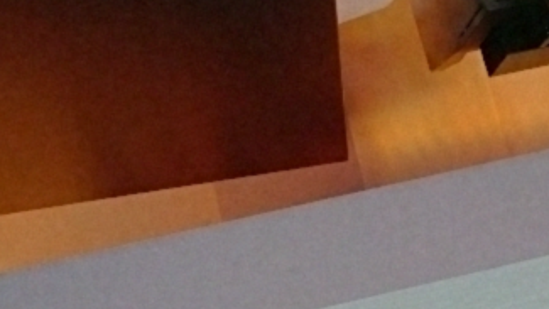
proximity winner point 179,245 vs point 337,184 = point 179,245
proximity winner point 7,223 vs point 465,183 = point 465,183
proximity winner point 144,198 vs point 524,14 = point 524,14
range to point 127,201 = 29.6 cm
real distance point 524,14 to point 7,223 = 11.8 cm
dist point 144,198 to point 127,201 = 0.3 cm
